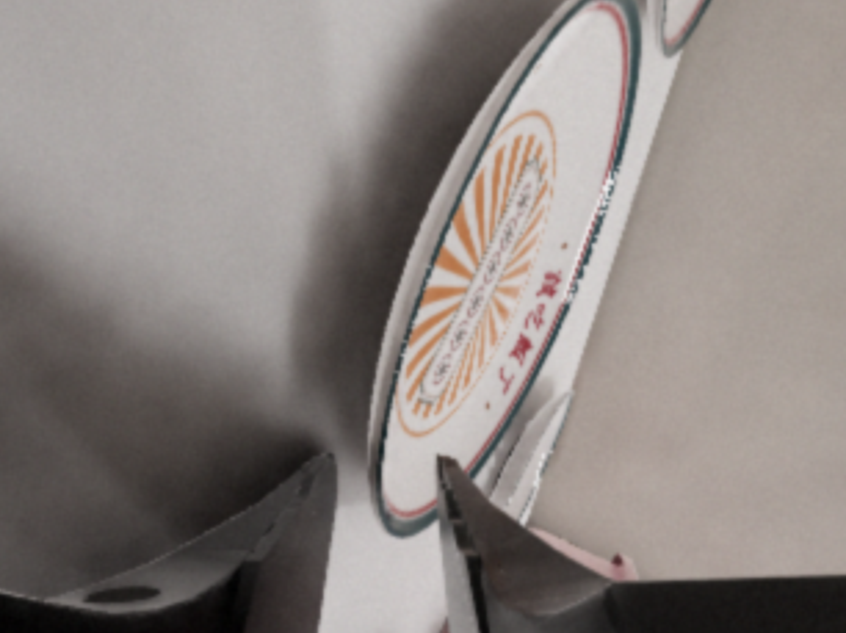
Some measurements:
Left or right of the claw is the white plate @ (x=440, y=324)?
Right!

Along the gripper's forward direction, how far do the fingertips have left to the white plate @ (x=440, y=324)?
About 4.0 cm, forward only.

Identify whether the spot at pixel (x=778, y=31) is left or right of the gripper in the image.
Confirmed: right.

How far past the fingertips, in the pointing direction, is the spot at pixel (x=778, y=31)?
About 32.1 cm along the axis.

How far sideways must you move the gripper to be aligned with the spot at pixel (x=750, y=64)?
It's 25.0 cm to the right.

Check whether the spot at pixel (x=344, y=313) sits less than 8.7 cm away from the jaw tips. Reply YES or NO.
YES

